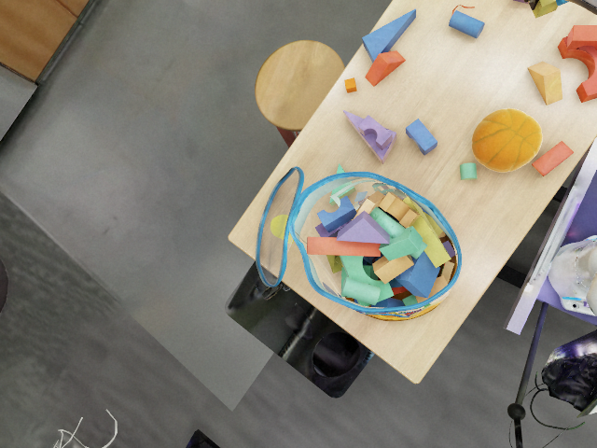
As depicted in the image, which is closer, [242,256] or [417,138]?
[417,138]

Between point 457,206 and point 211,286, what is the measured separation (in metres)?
1.51

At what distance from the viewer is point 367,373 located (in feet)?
6.55

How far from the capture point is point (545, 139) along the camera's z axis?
1.00m

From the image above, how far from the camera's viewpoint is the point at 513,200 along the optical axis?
1.00 m

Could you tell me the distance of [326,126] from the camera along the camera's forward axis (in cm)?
114.3

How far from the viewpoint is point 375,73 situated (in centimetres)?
110.6

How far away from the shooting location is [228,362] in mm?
2165

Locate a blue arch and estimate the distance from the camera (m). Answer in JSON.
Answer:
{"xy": [339, 216], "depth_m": 0.905}

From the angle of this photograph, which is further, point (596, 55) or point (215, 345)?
point (215, 345)

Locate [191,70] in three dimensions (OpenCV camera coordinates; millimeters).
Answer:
(-600, -862, 2448)

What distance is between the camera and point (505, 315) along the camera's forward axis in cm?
189.3

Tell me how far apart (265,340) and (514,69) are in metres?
1.17

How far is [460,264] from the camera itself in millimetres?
726

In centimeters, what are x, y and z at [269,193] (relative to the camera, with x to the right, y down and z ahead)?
(-7.8, -8.0, 115.6)

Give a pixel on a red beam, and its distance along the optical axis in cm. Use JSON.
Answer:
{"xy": [371, 249], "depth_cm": 88.6}

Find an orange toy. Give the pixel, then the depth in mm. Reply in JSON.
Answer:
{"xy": [517, 135], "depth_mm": 919}

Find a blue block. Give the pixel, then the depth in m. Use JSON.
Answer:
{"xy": [409, 279], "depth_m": 0.884}

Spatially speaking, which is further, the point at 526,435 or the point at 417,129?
the point at 526,435

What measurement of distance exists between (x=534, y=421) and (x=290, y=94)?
64.91 inches

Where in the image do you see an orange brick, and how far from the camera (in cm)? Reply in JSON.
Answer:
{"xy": [391, 267], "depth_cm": 88.9}

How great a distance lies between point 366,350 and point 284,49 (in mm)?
1105
